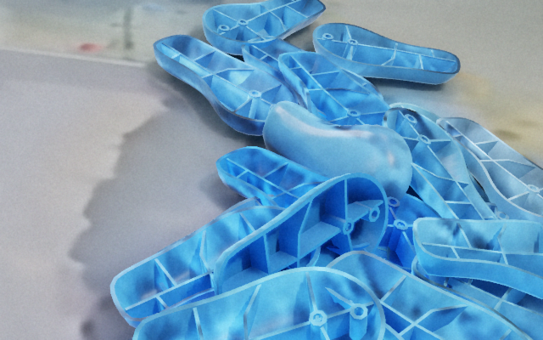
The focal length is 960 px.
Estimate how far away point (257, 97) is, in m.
0.414
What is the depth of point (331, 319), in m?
0.284
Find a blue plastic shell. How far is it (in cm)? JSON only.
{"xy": [351, 47], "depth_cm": 46.4}
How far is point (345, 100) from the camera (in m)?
0.420
